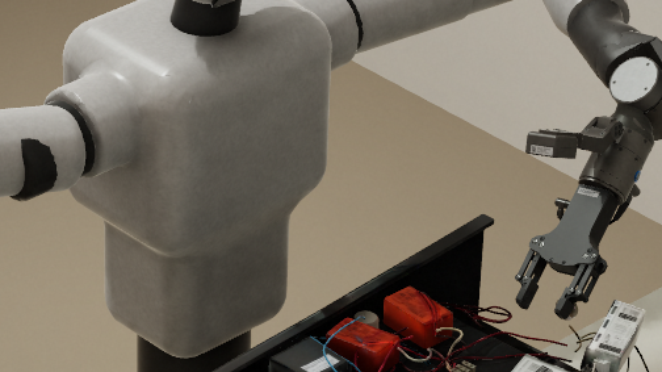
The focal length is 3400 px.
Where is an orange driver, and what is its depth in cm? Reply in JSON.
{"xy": [396, 310], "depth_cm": 357.6}
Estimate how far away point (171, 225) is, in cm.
362.0
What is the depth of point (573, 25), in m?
3.838
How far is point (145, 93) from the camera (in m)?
3.546
